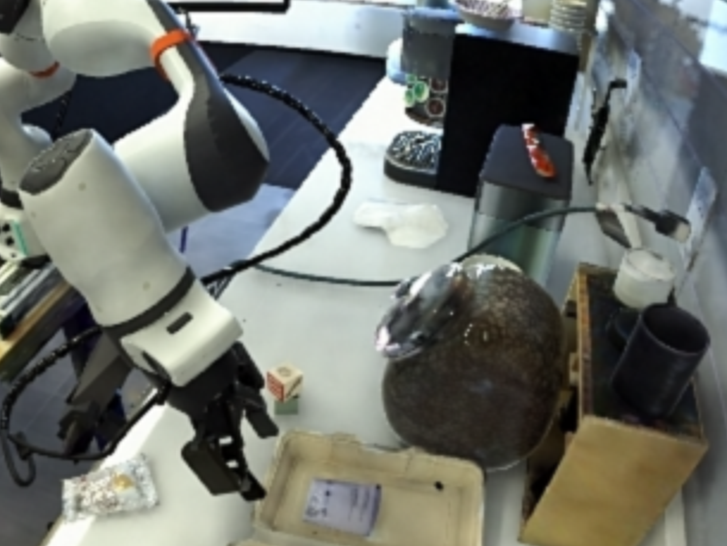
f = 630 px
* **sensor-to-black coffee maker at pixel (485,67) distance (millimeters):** 1088
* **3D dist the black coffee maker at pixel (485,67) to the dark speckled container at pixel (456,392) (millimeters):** 682
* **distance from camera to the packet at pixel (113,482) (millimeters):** 621
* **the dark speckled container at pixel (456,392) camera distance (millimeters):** 636
